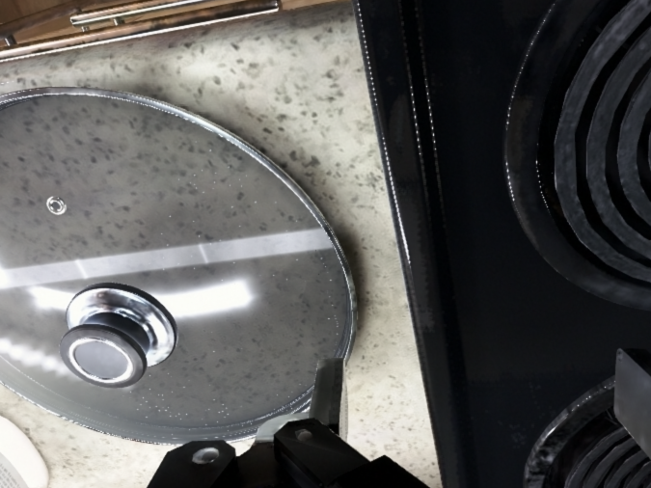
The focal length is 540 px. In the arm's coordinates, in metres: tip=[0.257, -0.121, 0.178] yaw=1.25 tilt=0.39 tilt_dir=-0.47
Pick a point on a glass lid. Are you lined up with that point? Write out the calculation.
Glass lid: at (163, 339)
Going straight down, the gripper lands at: (453, 220)
Offset right in the picture: about -0.158 m
Offset up in the picture: about -0.087 m
Picture right, in the arm's axes = (cos(yaw), sin(yaw)) = (cos(1.25), sin(1.25)) = (0.315, 0.949)
Picture up, in the arm's axes = (-sin(yaw), cos(yaw)) = (-0.949, 0.315)
Move = offset right * picture right + offset up * picture up = -0.158 * (0.315, 0.949) + (-0.087) * (-0.949, 0.315) = (0.033, -0.177) m
Target = tip + move = (0.257, -0.121) + (0.033, -0.177) = (0.290, -0.298) m
Length of the move = sqrt(0.033^2 + (-0.177)^2) = 0.180 m
Lined up (within 0.02 m)? 0.180 >= 0.02, so no
